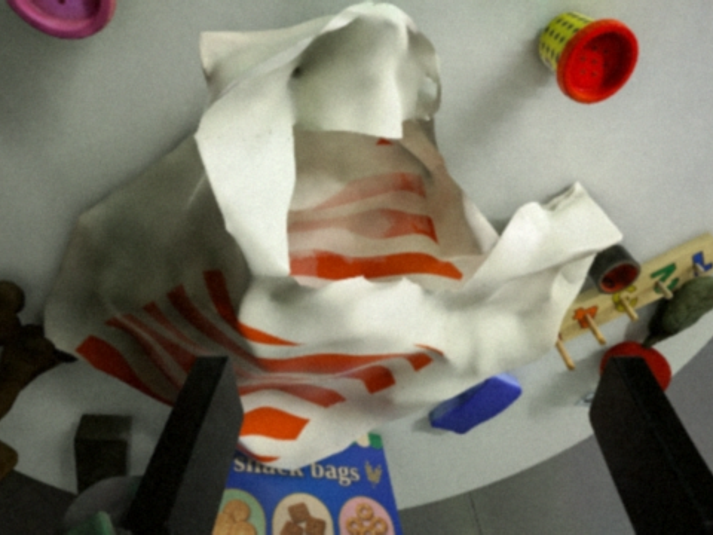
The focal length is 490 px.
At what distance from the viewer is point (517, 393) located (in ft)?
1.988

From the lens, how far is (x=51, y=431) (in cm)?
56.3

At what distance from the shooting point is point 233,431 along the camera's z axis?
0.111 metres

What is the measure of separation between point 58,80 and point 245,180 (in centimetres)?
18.1

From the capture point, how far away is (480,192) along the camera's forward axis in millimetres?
424

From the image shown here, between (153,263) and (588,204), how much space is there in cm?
36.3

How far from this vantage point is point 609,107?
1.262 feet

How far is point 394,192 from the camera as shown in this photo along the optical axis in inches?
16.05

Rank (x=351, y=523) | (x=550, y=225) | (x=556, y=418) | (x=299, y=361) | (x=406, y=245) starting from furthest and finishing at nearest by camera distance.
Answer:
(x=556, y=418)
(x=351, y=523)
(x=406, y=245)
(x=550, y=225)
(x=299, y=361)

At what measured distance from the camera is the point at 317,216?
400 millimetres

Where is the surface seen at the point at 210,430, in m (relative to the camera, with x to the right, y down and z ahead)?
(-0.028, 0.031, 0.096)

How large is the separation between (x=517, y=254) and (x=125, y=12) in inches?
12.39

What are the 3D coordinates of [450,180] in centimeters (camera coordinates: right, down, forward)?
(6.8, -6.3, 35.0)

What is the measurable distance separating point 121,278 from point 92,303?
0.202ft

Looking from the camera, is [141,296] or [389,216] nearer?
[141,296]

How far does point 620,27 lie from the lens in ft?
0.948

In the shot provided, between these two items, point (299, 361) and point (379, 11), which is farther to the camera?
point (299, 361)
